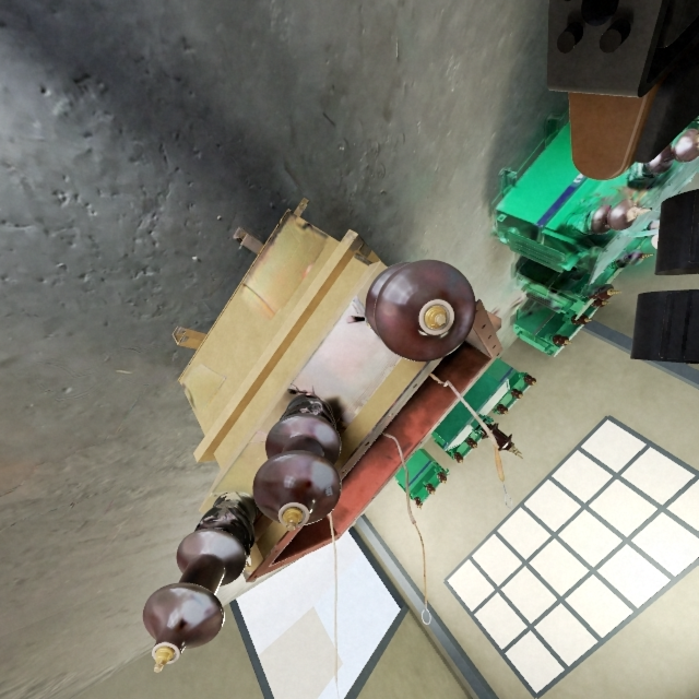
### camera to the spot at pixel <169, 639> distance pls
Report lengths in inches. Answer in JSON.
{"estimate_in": 16.8}

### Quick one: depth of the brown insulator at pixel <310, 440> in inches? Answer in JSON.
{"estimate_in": 19.3}

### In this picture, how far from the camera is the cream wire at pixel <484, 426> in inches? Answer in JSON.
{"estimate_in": 14.4}

